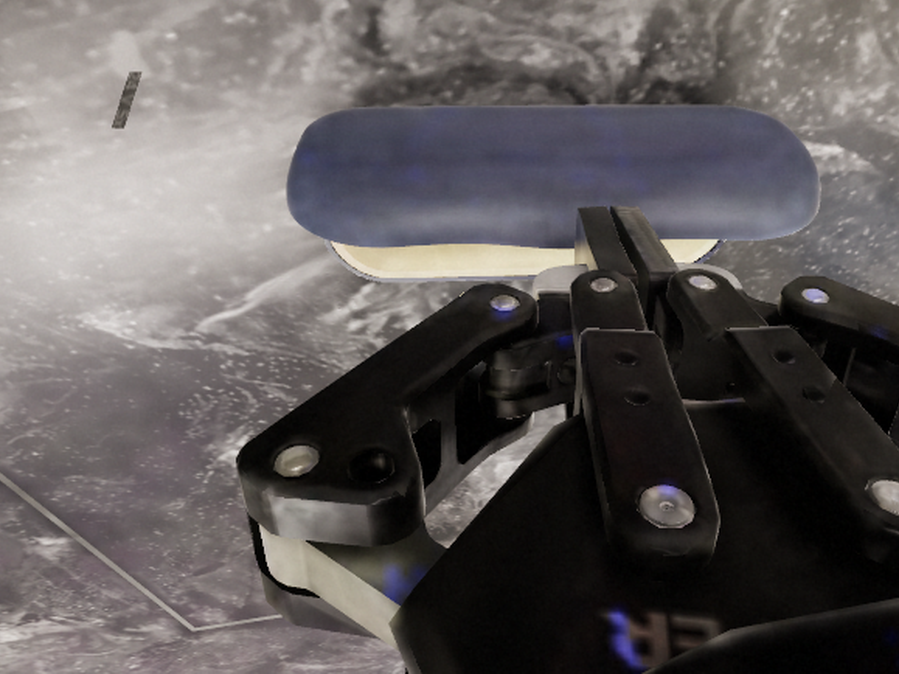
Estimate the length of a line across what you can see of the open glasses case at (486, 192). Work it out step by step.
Actual size: about 14.6 cm
Edges: (286, 196), (819, 187)
Size in pixels = sqrt((819 - 286)^2 + (196 - 187)^2) = 533 px
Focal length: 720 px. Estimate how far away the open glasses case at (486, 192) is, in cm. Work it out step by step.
Distance = focal length * actual size / size in pixels = 720 * 14.6 / 533 = 19.7 cm
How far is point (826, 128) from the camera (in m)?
0.27
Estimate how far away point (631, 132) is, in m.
0.21
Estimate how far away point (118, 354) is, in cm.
32.8
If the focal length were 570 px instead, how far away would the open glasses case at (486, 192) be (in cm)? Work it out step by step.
Distance = focal length * actual size / size in pixels = 570 * 14.6 / 533 = 15.6 cm
